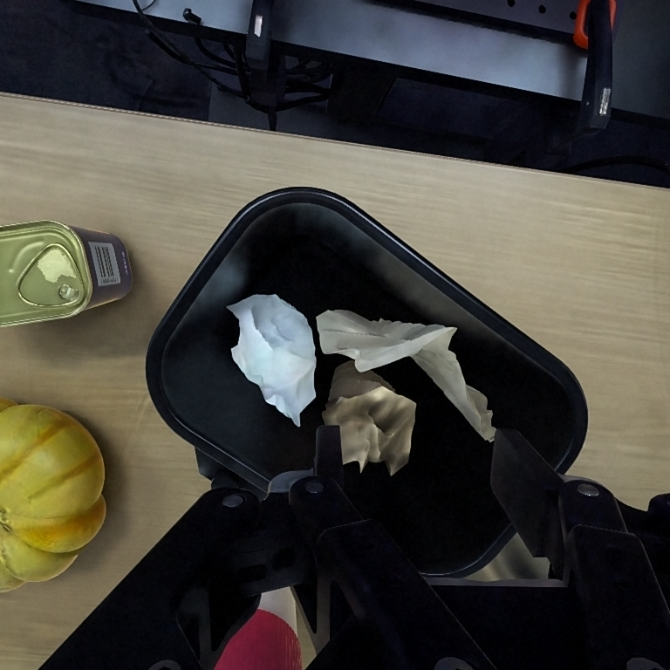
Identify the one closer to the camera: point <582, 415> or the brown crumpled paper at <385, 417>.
Point <582, 415>
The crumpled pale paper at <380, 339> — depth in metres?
0.245 meters
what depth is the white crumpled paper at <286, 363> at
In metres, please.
0.253 meters
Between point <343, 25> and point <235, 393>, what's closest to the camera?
Point <235, 393>
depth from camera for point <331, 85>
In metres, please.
0.534 meters
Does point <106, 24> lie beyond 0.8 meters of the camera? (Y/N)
Y
